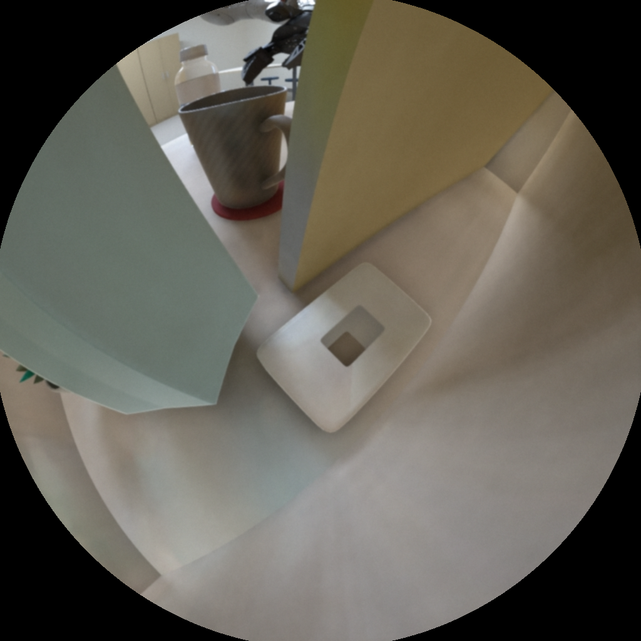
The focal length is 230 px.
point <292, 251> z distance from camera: 112 mm
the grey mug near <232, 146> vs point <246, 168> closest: The grey mug near <232, 146>
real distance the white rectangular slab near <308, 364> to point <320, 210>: 66 mm
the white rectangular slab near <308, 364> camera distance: 100 mm
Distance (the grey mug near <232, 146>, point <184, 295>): 134 mm
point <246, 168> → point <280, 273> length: 94 mm
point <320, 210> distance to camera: 82 mm
